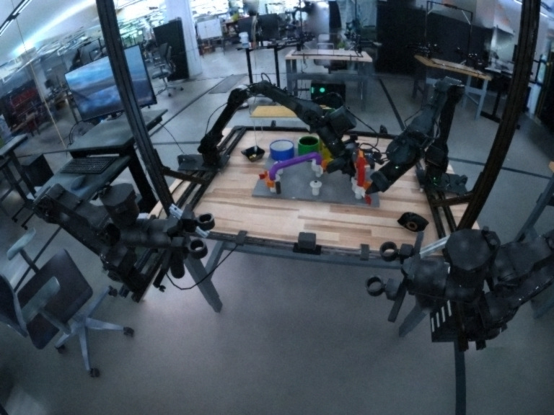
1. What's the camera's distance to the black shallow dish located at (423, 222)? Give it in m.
I'd say 0.747 m.
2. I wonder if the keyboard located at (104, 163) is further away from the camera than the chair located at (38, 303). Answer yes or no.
Yes
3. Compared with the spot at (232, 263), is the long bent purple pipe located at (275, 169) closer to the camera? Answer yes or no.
Yes
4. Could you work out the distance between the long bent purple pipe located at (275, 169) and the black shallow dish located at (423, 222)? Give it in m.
I get 0.523 m.
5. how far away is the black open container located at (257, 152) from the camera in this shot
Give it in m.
1.137 m.
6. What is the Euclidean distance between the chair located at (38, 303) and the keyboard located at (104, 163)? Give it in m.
0.760 m
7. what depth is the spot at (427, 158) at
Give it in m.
Roughly 0.819 m from the viewpoint.
